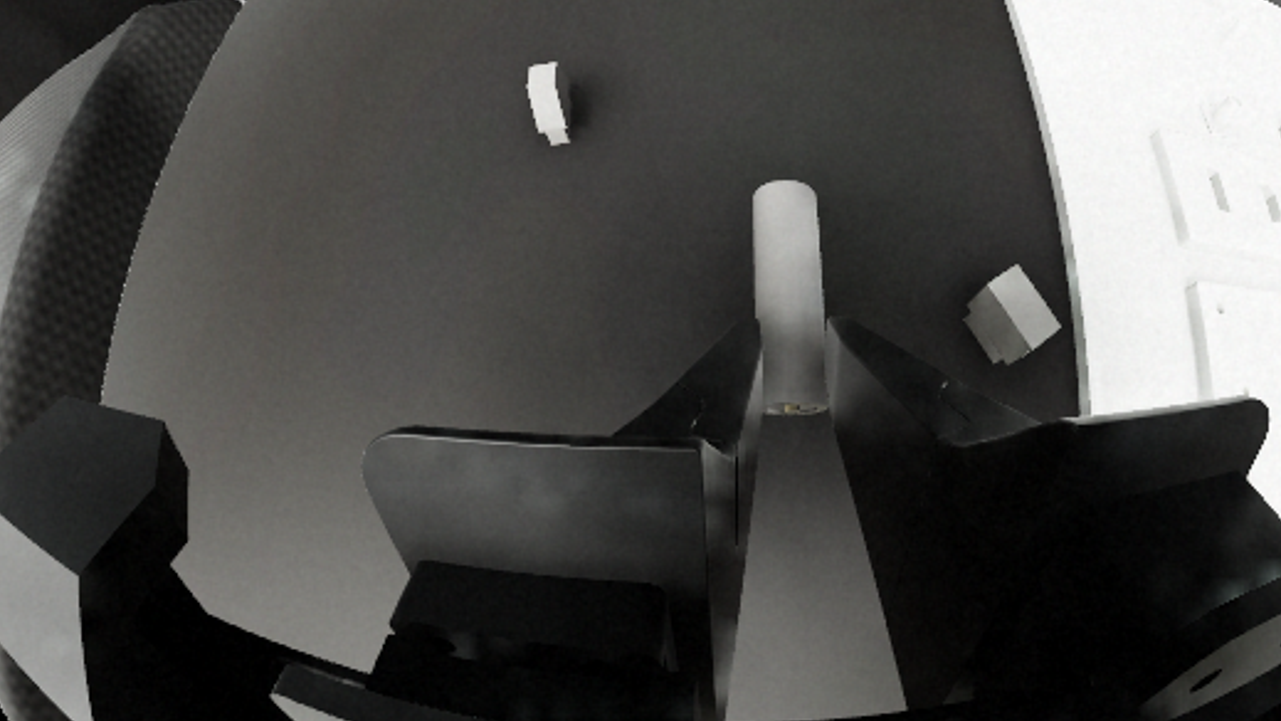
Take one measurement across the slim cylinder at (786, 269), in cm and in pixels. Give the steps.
Real size ≈ 5.0 cm
Edge pixels: (782, 180), (795, 414)
Size in the image = √((795 - 782)² + (414 - 180)²) = 234 px
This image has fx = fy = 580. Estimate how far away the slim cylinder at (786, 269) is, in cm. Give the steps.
Depth = focal length · real size / size in the image = 580 · 5.0 / 234 = 12.4 cm
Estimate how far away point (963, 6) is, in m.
0.216
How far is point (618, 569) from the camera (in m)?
0.043
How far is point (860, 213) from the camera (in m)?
0.178
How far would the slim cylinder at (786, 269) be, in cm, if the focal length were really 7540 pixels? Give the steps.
Depth = focal length · real size / size in the image = 7540 · 5.0 / 234 = 161.1 cm
